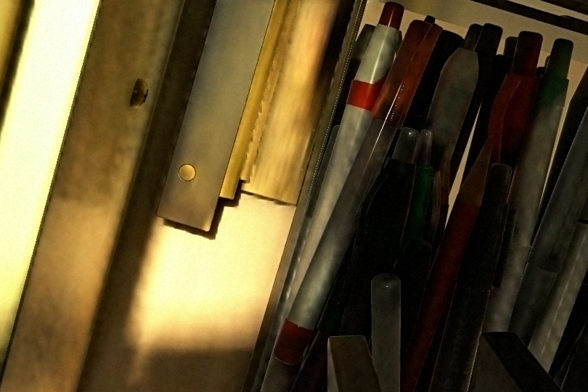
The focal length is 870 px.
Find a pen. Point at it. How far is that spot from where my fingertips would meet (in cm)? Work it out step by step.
Where the fingertips would meet: pixel (417, 380), depth ≈ 17.0 cm
Pen: pixel (542, 258), depth ≈ 27.2 cm
Ahead = object depth - fingertip depth = 27.2 - 17.0 = 10.2 cm
Right of the fingertips ≈ 5.0 cm
Down from the fingertips ≈ -1.8 cm
Distance = sqrt(ahead^2 + right^2 + down^2) = sqrt(10.2^2 + 5.0^2 + (-1.8)^2) = 11.5 cm
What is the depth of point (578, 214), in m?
0.27
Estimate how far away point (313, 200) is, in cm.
28.4
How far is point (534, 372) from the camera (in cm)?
14.9
